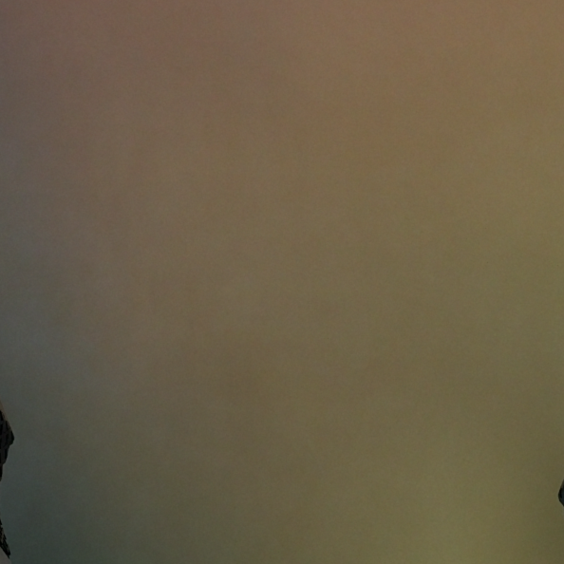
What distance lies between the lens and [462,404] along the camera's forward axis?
262 mm

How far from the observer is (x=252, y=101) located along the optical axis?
26.1cm

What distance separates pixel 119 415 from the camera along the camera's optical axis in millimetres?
265

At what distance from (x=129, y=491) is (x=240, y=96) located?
15.8 cm

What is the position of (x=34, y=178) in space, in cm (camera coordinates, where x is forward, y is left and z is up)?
(26.4, 9.4, 3.9)

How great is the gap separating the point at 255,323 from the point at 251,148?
0.066 metres

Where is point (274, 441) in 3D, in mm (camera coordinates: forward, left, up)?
(264, 3, -62)

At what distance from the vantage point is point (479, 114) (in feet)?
0.849

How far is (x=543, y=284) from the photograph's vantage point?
0.260 meters

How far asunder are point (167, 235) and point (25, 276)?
0.057 meters

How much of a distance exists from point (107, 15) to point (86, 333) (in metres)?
0.120

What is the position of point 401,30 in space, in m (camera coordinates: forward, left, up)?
(0.259, -0.044, 0.094)

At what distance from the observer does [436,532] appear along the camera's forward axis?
0.864 feet

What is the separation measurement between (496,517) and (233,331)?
12.5 centimetres

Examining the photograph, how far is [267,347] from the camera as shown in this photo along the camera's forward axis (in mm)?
263

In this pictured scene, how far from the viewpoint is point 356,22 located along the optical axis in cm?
25.9

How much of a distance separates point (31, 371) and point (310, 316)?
0.110 meters

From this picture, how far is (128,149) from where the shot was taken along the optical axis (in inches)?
10.34
